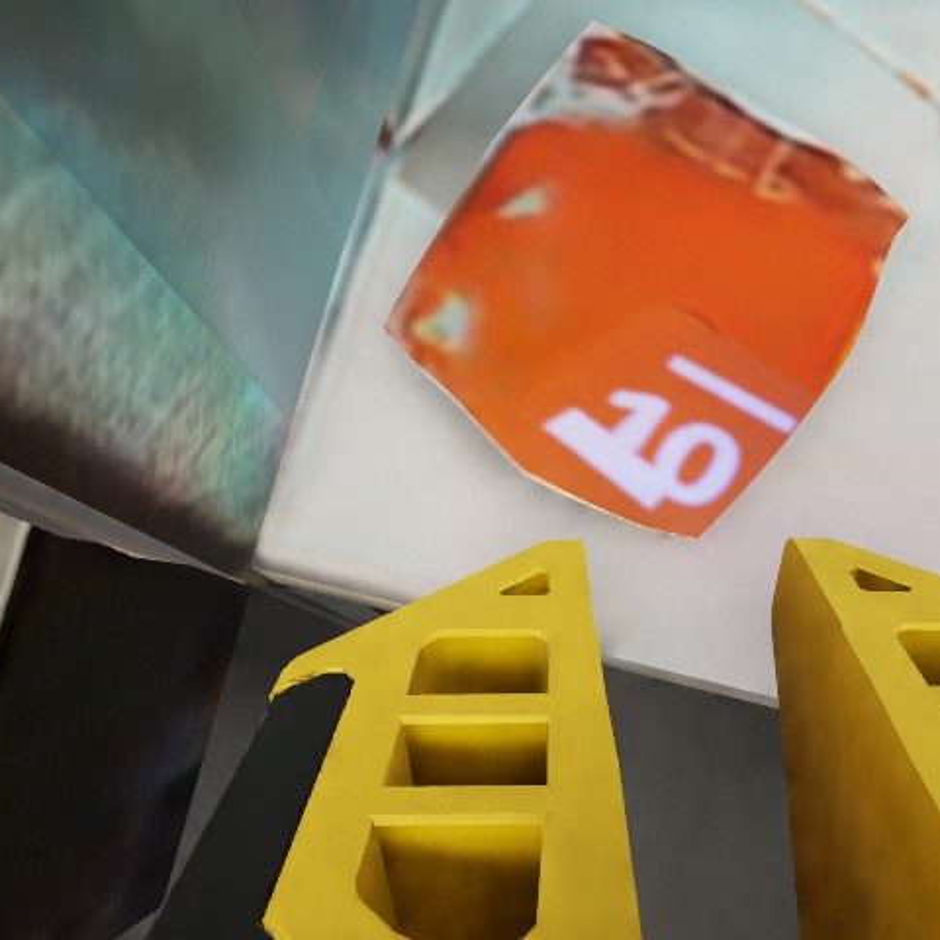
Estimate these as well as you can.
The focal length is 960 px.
Prompt: The orange packet at (660,390): still ahead of the fingertips after they advance 0.1 m in the direction they face? Reply YES or NO.
Response: NO

Prompt: I need to know which of point (798,433) and point (494,222) is closer to the gripper fingertips.
Response: point (798,433)

Prompt: Which way, and how far, should the hand shift sideways to be centered on point (314,351)? Give it in metres.
Response: left by 0.05 m

Prompt: Estimate how far from the lens point (314,351) is. Give it in metres.
Response: approx. 0.16 m

